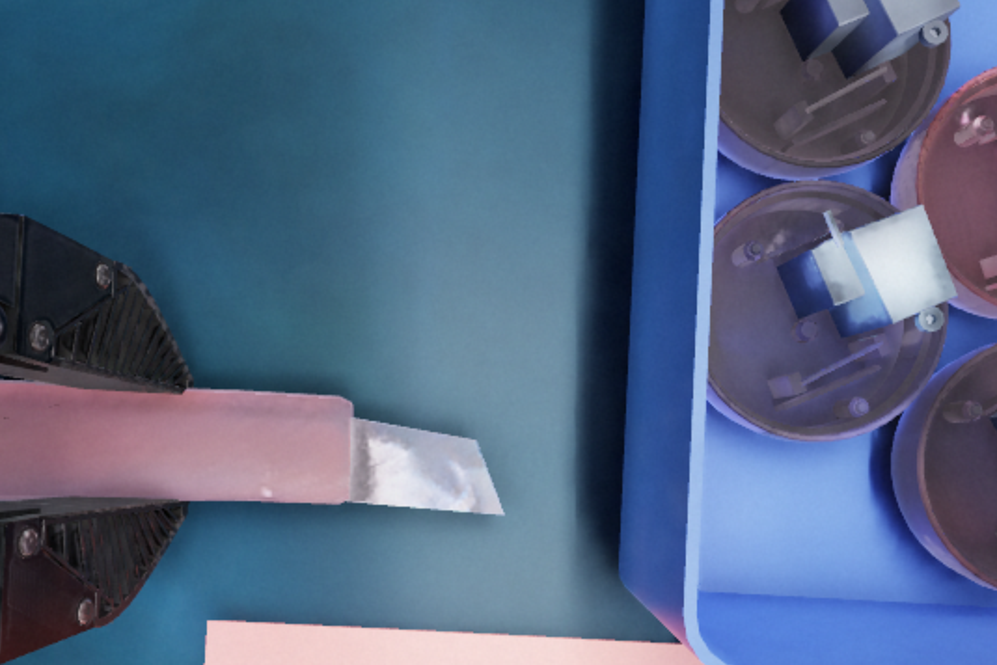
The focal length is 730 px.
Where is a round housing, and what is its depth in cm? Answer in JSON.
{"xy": [846, 297], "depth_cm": 17.2}
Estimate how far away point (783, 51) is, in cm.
19.1
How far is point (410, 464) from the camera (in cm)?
18.7
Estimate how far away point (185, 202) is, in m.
0.204
